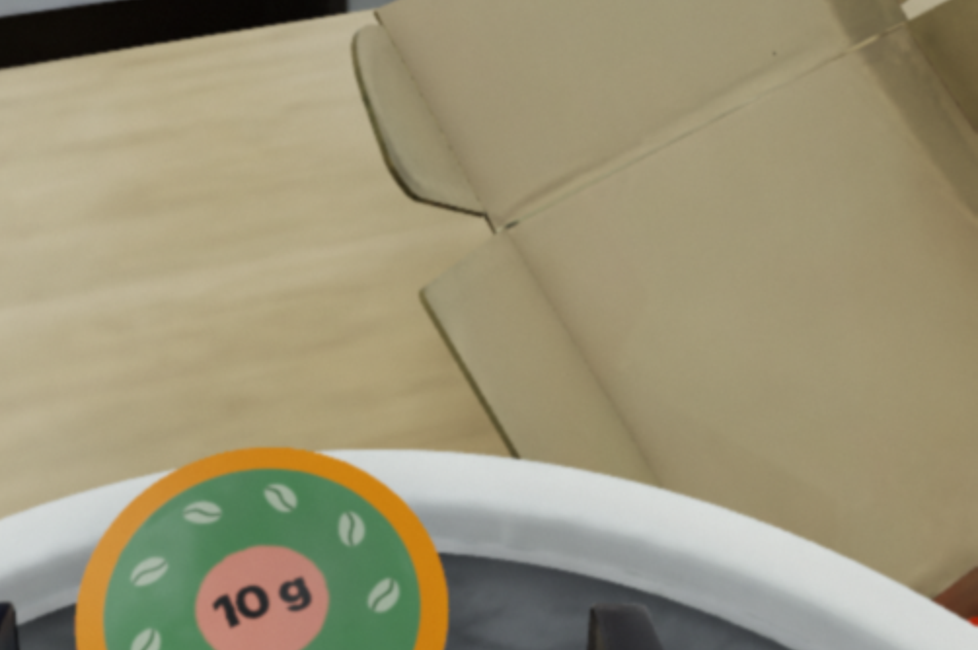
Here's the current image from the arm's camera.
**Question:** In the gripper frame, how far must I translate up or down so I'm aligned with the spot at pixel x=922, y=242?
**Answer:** up: 0.5 centimeters

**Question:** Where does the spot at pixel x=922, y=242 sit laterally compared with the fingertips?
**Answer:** right: 17.6 centimeters

